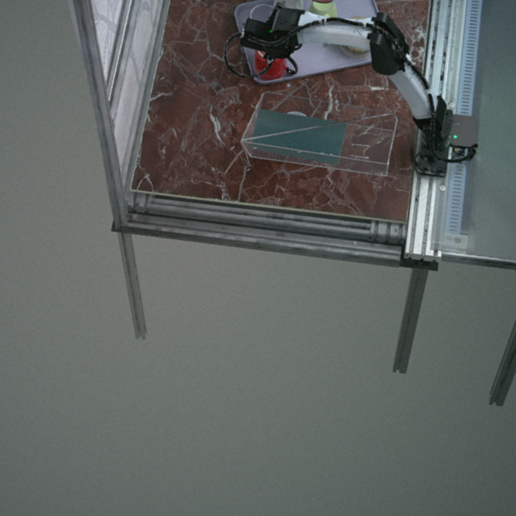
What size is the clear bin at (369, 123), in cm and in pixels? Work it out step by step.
True size ≈ 33.4 cm
Edge pixels: (249, 122), (392, 146)
Apparent size = sqrt((392 - 249)^2 + (146 - 122)^2) = 145 px
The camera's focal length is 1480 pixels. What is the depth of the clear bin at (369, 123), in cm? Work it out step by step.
Distance from the camera = focal length * true size / apparent size = 1480 * 33.4 / 145 = 340.9 cm
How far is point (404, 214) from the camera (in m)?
3.71
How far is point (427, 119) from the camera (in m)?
3.65
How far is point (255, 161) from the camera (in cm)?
380.2
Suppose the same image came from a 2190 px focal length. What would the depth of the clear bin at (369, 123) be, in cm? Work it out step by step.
Distance from the camera = focal length * true size / apparent size = 2190 * 33.4 / 145 = 504.5 cm
